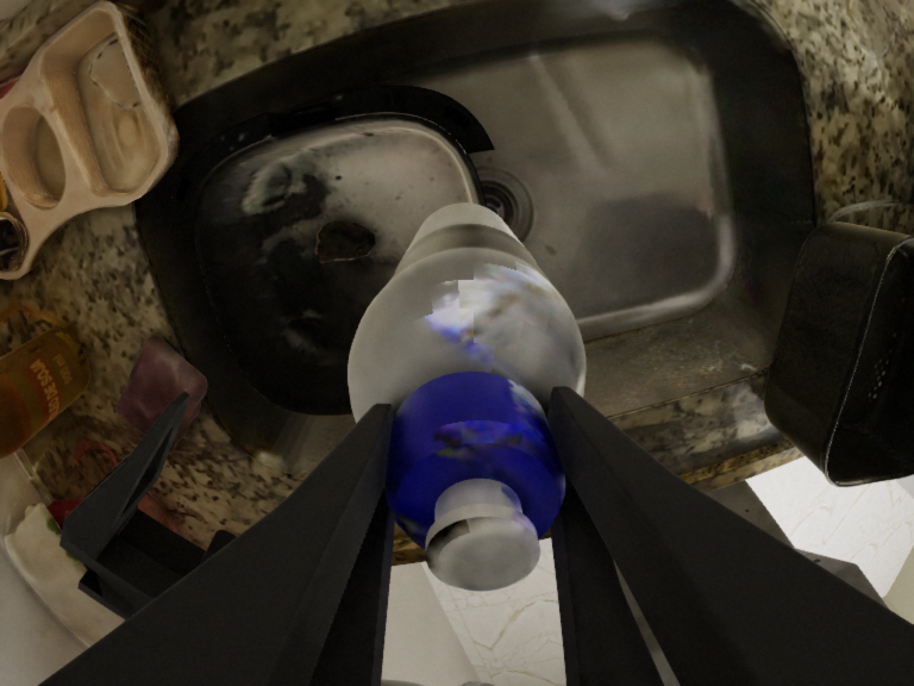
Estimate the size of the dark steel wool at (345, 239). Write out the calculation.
Real size ≈ 5.6 cm
Edges: (316, 243), (374, 236)
Apparent size = sqrt((374 - 316)^2 + (243 - 236)^2) = 58 px
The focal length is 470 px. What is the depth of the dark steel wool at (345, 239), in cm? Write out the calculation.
Depth = focal length * real size / apparent size = 470 * 5.6 / 58 = 45.4 cm
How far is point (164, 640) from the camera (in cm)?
2.6
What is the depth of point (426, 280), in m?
0.09
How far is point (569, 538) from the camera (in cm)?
6.8
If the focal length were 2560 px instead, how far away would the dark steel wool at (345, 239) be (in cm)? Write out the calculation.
Depth = focal length * real size / apparent size = 2560 * 5.6 / 58 = 247.2 cm
